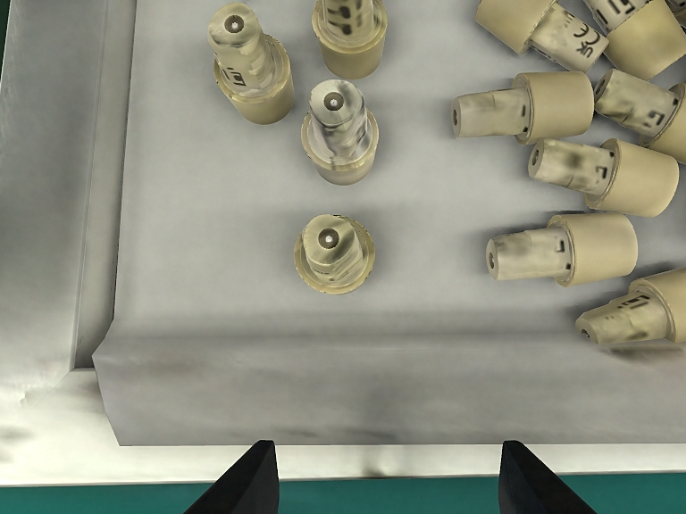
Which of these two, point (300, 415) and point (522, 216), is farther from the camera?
point (522, 216)

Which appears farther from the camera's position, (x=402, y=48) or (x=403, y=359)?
(x=402, y=48)

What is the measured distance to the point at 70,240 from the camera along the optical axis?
15.8cm

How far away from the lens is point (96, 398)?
15.1 cm

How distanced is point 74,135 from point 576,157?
0.146 meters

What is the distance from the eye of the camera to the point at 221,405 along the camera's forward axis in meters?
0.141

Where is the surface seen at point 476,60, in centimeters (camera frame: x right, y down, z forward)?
(4.4, -6.5, 17.9)

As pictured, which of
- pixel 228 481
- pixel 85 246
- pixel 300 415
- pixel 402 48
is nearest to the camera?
pixel 228 481

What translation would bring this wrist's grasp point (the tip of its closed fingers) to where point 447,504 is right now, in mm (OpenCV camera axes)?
(23, 35, 60)

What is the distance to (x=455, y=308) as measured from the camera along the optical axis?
0.166 metres

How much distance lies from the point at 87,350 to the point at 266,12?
12.1 centimetres

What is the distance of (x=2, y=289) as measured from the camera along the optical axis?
0.157 meters

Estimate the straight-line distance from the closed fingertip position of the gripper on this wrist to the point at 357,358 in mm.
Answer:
45

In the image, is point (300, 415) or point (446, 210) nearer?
point (300, 415)

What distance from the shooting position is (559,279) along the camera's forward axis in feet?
0.523

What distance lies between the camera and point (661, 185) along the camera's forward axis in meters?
0.150

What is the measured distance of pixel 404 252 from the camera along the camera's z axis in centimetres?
16.9

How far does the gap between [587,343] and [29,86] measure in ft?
0.581

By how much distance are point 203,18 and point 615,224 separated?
147 millimetres

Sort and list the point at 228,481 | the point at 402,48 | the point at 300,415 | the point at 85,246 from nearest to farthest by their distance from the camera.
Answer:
the point at 228,481 < the point at 300,415 < the point at 85,246 < the point at 402,48

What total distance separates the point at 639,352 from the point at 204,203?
13.5 centimetres

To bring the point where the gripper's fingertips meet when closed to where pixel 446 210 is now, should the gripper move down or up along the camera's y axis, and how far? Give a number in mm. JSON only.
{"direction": "up", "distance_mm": 55}

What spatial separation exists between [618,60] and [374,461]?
0.464 feet

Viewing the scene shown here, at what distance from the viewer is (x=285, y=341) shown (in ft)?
0.513

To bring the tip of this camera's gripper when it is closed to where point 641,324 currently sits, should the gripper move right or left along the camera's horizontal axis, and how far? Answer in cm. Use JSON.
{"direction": "right", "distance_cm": 7.4}

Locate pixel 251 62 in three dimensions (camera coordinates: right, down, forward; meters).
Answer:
(-0.024, -0.052, 0.146)

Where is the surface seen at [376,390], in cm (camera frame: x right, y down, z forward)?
(0.9, 3.5, 14.1)
